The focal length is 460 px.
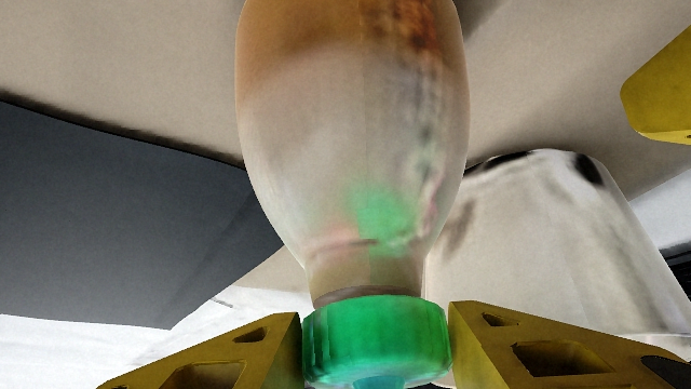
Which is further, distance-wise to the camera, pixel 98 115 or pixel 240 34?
pixel 98 115

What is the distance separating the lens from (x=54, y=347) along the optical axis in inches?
18.30

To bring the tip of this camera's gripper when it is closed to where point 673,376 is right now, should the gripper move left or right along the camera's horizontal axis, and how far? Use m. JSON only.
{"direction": "right", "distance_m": 0.036}

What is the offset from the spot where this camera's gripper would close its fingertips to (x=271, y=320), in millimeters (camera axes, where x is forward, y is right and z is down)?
(-8, -20, -4)

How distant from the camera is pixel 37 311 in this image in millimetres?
356

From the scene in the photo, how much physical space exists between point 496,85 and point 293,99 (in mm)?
100

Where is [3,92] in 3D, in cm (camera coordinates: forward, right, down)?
(16.2, -12.1, -3.6)

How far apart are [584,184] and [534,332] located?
13.8cm

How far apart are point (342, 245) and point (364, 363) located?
0.078 feet

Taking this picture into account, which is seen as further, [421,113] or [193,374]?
[421,113]

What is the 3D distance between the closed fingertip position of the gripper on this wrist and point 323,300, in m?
0.01

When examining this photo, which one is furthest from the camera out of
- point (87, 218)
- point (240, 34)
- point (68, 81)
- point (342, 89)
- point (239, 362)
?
point (87, 218)

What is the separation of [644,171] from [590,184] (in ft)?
0.19

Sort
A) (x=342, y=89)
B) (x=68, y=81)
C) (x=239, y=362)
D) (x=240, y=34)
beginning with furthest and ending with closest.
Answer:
(x=68, y=81), (x=240, y=34), (x=342, y=89), (x=239, y=362)

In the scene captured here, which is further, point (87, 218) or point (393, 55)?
point (87, 218)

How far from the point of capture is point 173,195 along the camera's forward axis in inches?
8.54

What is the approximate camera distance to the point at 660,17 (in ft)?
0.48

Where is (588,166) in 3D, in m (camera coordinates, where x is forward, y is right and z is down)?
(0.199, 0.106, -0.012)

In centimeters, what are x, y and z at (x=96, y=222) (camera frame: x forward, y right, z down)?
(23.6, -12.8, 1.4)

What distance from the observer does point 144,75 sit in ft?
0.52

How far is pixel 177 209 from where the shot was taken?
0.23 meters

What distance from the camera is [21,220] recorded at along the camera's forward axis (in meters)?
0.23

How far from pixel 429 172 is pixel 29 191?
0.642ft

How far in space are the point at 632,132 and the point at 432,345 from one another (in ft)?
0.54

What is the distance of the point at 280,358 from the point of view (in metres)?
0.08

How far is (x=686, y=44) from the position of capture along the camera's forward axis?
0.345 ft

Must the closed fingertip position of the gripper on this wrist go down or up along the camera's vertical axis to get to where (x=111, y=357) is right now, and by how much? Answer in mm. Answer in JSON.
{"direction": "down", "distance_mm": 155}
